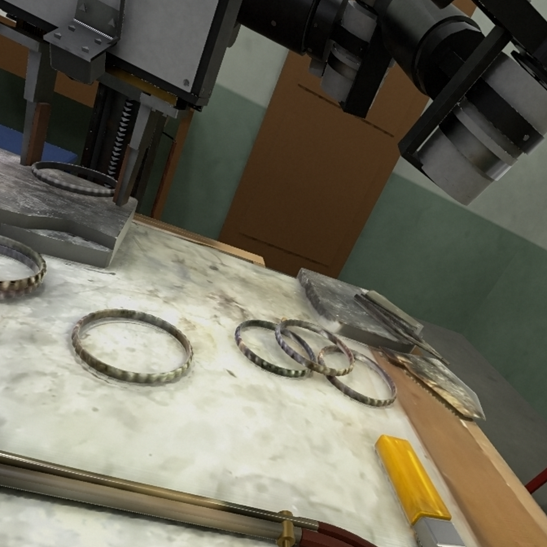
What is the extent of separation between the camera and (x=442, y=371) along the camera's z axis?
0.385 meters

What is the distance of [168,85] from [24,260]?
148 mm

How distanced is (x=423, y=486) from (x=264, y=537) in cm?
9.9

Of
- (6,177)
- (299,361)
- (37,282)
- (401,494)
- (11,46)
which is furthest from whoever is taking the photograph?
(11,46)

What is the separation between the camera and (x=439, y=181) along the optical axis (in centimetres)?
41.8

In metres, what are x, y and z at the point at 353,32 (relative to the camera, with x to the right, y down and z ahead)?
(0.126, -0.362, 0.700)

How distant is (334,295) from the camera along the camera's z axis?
1.437ft

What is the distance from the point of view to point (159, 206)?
2145mm

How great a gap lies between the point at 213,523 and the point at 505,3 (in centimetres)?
41.0

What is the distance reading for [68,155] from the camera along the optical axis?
67.37 inches

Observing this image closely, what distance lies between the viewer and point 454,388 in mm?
360

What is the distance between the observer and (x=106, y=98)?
3.413 ft

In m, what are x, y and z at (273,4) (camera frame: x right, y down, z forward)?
(0.004, -0.400, 0.709)

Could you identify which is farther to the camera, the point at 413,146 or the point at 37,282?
the point at 413,146

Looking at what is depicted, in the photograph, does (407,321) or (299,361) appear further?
(407,321)

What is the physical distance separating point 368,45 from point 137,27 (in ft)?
1.567

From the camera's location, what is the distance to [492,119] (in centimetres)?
37.8
